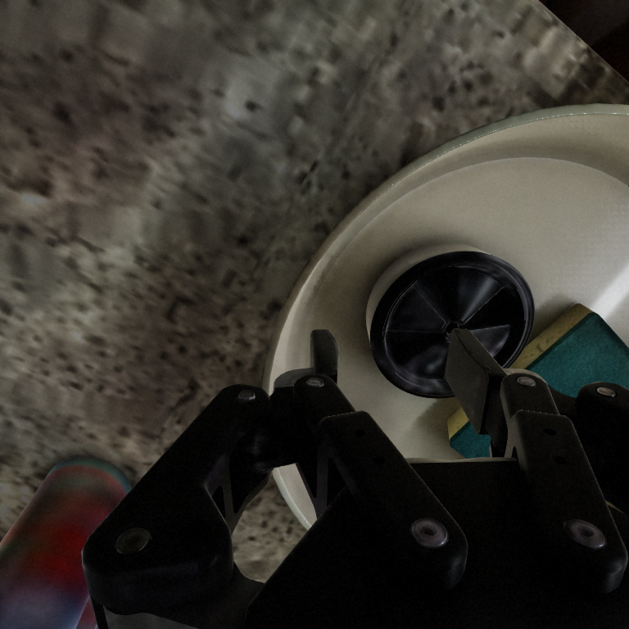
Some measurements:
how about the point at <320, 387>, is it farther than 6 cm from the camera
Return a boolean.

True

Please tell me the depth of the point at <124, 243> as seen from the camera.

The point at <124, 243> sits about 24.3 cm away.

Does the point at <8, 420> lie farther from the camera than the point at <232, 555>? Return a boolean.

True

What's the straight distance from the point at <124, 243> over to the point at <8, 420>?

Somewhere around 14.3 cm.

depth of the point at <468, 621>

The point at <468, 621> sits about 6.3 cm away.

